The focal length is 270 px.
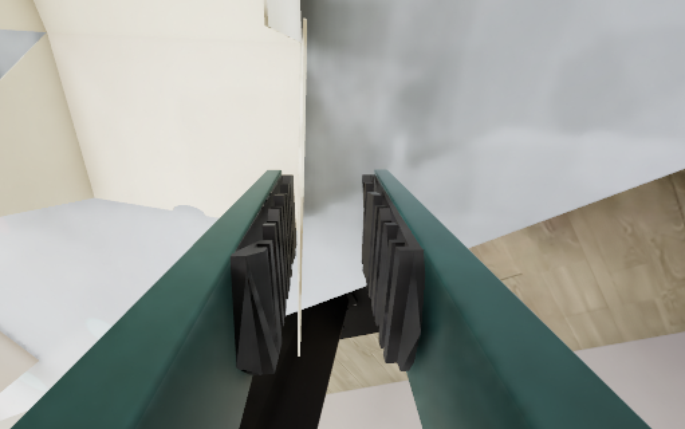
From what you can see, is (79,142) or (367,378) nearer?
(79,142)

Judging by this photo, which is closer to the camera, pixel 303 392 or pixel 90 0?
pixel 90 0

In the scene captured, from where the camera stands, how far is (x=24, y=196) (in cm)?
12.7

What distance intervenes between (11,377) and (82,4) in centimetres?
43.0

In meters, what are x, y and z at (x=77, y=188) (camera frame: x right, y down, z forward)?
(-0.143, -0.014, 0.143)

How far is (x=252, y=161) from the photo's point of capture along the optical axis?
123mm

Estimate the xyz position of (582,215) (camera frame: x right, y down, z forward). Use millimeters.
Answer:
(802, -1, 919)

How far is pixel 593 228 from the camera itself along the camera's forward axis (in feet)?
3.063

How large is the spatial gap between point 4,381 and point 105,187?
355 millimetres

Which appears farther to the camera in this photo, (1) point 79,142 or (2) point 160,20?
(1) point 79,142

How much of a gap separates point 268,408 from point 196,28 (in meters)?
0.512

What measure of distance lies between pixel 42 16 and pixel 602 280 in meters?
1.458

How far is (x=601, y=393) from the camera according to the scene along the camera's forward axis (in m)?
0.020

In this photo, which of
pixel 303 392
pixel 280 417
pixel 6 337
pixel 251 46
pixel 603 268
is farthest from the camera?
pixel 603 268

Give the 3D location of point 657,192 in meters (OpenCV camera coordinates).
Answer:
(0.962, -0.071, 0.840)

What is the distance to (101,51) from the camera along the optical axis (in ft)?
0.385

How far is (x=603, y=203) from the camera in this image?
2.908 ft

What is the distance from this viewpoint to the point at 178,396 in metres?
0.023

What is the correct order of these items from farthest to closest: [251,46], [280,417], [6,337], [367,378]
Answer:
[367,378], [280,417], [6,337], [251,46]

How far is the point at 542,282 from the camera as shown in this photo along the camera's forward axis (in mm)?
1076

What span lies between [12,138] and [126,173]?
0.140ft

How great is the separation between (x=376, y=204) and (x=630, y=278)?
141.0 cm

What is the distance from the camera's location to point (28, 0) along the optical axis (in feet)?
0.366
